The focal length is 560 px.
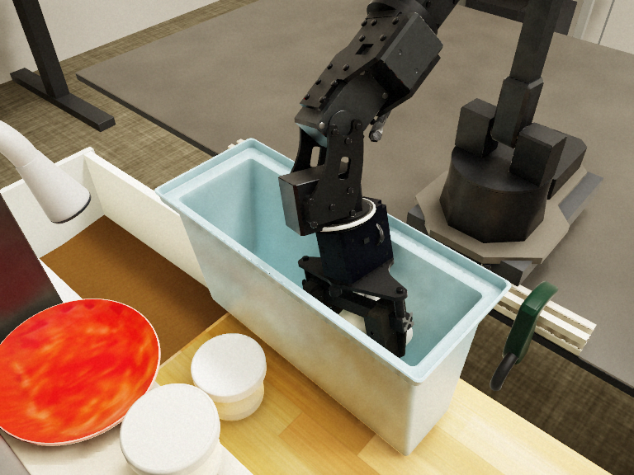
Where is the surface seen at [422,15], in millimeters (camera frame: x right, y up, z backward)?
(63, 133, -335)

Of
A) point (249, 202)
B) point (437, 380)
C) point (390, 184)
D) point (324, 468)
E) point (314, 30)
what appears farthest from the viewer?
point (314, 30)

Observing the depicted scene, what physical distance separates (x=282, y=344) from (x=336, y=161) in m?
0.192

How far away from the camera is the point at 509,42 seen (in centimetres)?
104.9

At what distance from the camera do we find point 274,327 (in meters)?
0.458

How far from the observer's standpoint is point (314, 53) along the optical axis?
1.023 m

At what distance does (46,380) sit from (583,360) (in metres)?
0.463

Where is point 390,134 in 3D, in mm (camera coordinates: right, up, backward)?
(108, 151, -823)

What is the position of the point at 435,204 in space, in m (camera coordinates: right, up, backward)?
(0.132, 0.036, -0.624)

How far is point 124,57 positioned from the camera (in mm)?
1018

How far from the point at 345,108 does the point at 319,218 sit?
0.224 ft

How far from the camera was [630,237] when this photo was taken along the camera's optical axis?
0.658m

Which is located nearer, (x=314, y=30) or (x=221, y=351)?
(x=221, y=351)

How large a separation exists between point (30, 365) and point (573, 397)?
124.5cm

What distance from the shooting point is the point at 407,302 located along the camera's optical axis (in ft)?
1.410

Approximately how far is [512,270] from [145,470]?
423mm

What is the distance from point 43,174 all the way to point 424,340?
315mm

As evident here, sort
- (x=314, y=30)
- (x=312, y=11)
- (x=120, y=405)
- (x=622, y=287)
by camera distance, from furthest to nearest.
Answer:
1. (x=312, y=11)
2. (x=314, y=30)
3. (x=622, y=287)
4. (x=120, y=405)

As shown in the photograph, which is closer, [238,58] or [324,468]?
[324,468]

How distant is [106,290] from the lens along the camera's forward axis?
28.29 inches

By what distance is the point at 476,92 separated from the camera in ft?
2.990

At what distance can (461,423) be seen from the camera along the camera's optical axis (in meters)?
0.445

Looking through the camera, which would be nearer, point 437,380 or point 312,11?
point 437,380
